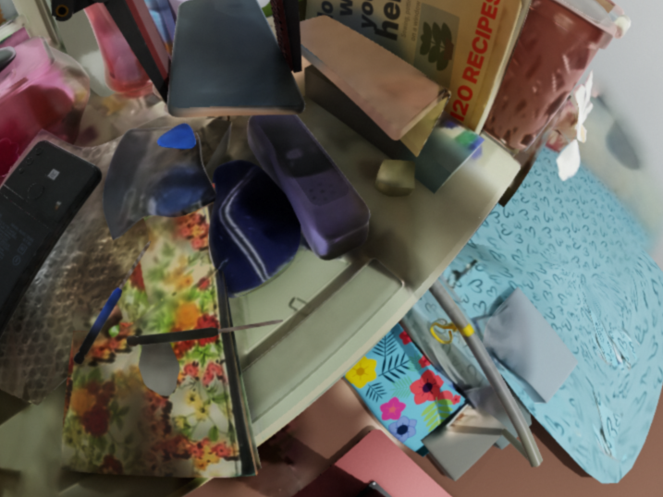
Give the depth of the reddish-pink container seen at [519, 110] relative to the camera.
I'd estimate 23 cm.
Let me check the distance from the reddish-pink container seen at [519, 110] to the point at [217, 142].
23 cm or so.
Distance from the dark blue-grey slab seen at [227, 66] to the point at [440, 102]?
Just about 15 cm.
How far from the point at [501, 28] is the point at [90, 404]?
I get 32 cm.
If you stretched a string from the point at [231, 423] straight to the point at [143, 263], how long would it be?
Close to 10 cm.
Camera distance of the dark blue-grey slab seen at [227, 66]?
Its depth is about 15 cm.
